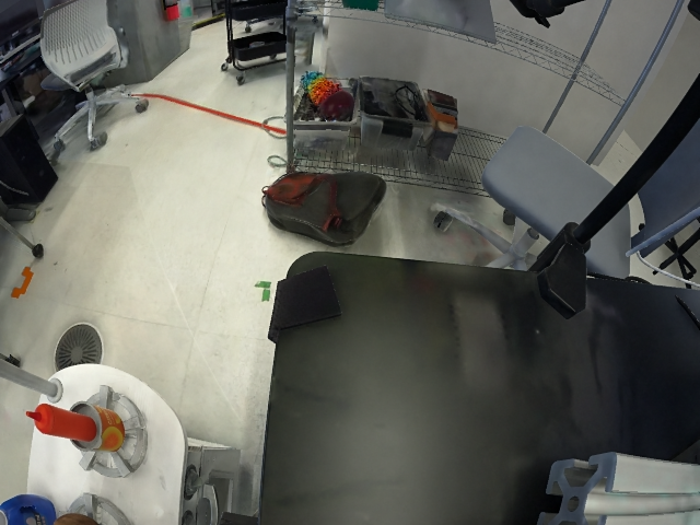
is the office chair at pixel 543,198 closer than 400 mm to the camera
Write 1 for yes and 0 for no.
0
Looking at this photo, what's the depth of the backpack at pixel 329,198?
Approx. 982 mm
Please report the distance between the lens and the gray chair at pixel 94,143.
Approx. 1259 mm
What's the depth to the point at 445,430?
Approx. 117 mm
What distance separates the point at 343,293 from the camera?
Approx. 149 mm
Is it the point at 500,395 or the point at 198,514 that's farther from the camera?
The point at 198,514
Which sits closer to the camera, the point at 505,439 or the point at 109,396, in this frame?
The point at 505,439
